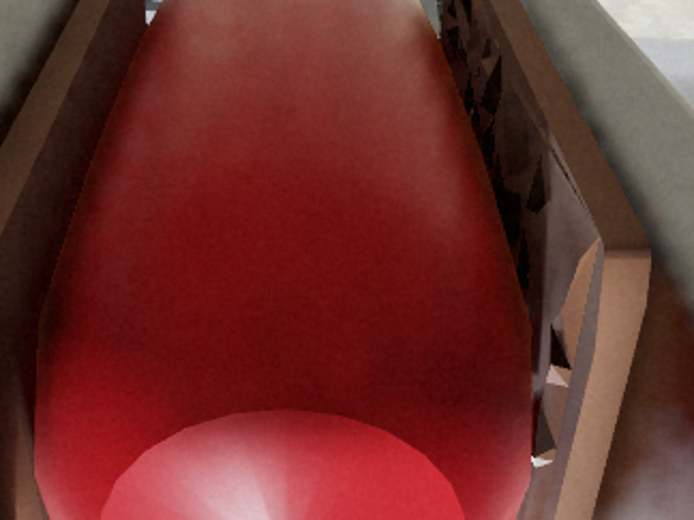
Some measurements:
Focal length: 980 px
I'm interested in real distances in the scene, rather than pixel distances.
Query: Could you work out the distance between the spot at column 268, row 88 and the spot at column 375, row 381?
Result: 2 centimetres or so.
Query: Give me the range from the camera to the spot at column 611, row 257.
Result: The camera is 4 centimetres from the spot at column 611, row 257.
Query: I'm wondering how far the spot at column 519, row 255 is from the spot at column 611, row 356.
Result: Best guess: 1 centimetre.
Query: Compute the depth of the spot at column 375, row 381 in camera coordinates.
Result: Estimated at 4 centimetres.
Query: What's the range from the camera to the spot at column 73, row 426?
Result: Roughly 4 centimetres from the viewpoint.
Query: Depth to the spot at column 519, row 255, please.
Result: Maybe 5 centimetres.
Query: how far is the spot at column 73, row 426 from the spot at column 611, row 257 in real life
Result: Estimated: 2 centimetres.
